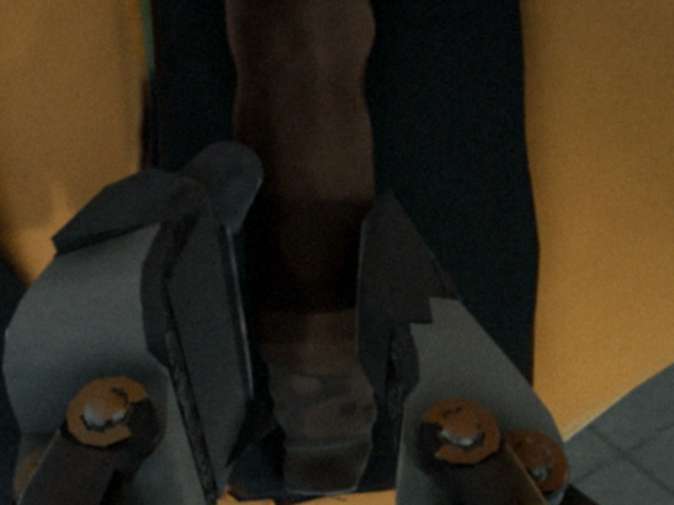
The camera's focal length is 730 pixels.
Relative to the camera, point <199, 131> sits at a depth of 16 centimetres.
Of point <295, 359> and point <302, 116>, nearest the camera position is point <302, 116>.
As far as I can tell, point <378, 89> is 15 centimetres from the camera.
Depth-wise, of point <71, 225> and point <191, 23>, the nearer is point <71, 225>.
The distance from the camera to point <443, 230> comes out to 17 centimetres.
The actual distance between point <71, 225> and point <199, 131> is close to 7 centimetres.
